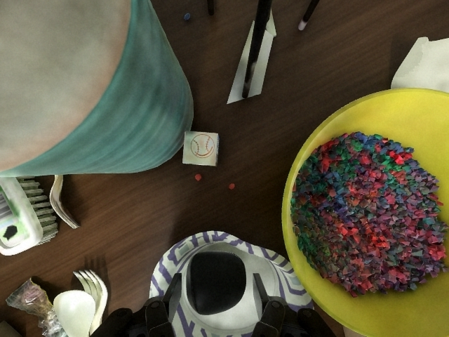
**How far left or right should I steer the arm to line up with the plastic utensil at column 102, row 293? (in centimeters)**
left 12.4

**does the gripper need to shift left to line up with the spot at pixel column 438, row 15**
no

**The spot at pixel column 118, row 295, left of the hand or right of it?**
left

**How far ahead, along the approach direction, is the plastic utensil at column 102, row 293 from the gripper fingers? (in centimeters)**
1.9

**Does the end effector need a leftward or rightward shift to align with the spot at pixel column 278, row 121?**
right

**depth of the spot at pixel column 278, row 121
(in centimeters)**
18.5

**How far does the camera sit from the spot at pixel column 118, row 295? (in centimeters)**
18.6

**Robot self-check: advance 3 centimetres in gripper direction; still short of the spot at pixel column 438, row 15?**
no

